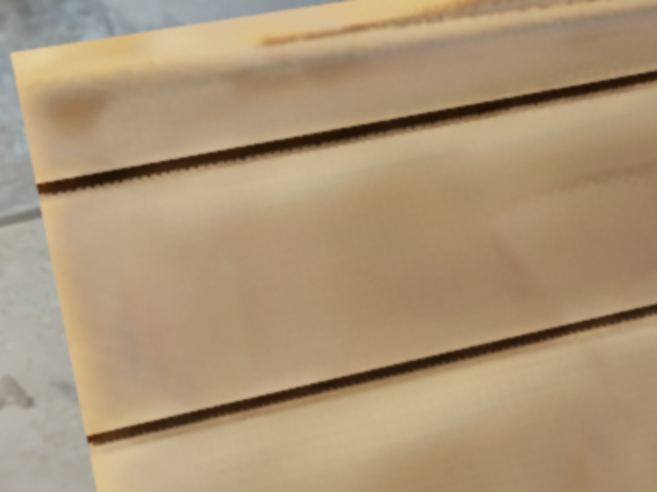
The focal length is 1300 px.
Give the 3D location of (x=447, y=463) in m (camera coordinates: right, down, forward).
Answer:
(0.012, 0.021, 0.126)

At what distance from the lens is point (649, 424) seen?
12.9 cm

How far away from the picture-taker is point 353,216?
5.31 inches

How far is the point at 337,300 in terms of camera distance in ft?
0.43

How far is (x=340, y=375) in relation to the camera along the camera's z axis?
12.9cm

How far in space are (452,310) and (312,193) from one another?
0.062 feet

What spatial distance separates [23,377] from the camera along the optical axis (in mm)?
527

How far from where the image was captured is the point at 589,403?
0.426 feet

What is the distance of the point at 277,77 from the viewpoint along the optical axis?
140 mm

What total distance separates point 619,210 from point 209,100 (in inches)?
1.78

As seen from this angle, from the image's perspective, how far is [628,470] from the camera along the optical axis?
0.13 metres

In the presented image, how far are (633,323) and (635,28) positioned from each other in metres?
0.04

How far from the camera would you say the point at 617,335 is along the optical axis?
0.436ft

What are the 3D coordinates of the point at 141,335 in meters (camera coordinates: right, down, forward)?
(-0.018, 0.009, 0.128)

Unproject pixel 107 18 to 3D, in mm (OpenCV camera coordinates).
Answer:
(-95, -99, 575)
